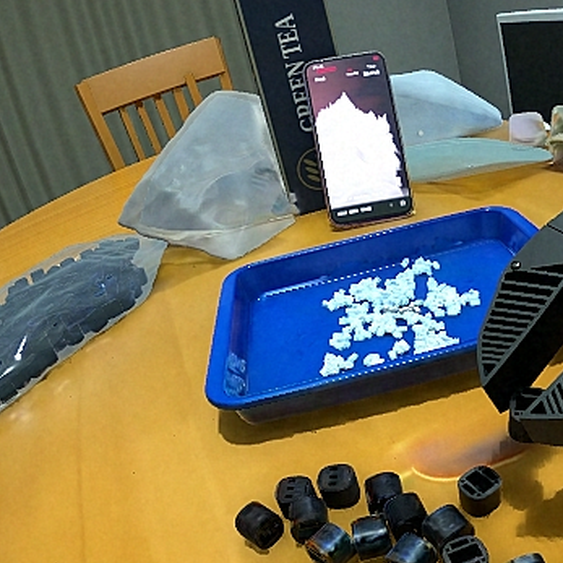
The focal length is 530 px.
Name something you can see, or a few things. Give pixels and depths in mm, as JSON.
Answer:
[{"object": "phone", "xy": [362, 143], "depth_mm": 463}, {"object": "translucent bag", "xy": [226, 192], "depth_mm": 505}, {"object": "dark box", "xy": [284, 34], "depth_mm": 460}]

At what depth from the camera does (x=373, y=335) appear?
0.31 metres

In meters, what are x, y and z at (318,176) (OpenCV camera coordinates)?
(0.036, -0.104, 0.518)

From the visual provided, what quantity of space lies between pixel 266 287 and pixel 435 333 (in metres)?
0.14

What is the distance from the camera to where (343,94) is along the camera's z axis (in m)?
0.46

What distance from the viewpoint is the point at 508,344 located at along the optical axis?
0.512 ft

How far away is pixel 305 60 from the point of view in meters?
0.47

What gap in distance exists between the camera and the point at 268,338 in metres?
0.34

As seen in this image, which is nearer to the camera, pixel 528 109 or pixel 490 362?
pixel 490 362

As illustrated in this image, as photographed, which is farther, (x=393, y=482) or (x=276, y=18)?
(x=276, y=18)

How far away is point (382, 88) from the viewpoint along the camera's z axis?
1.502 feet

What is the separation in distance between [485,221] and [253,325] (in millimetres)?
184

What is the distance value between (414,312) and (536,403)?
6.92 inches

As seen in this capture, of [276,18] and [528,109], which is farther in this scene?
[528,109]

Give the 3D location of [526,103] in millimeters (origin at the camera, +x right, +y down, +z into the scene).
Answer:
(542, -413, 1068)

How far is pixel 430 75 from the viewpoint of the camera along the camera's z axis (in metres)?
0.74

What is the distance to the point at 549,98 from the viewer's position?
99.0 cm

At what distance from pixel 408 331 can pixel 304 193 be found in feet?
0.85
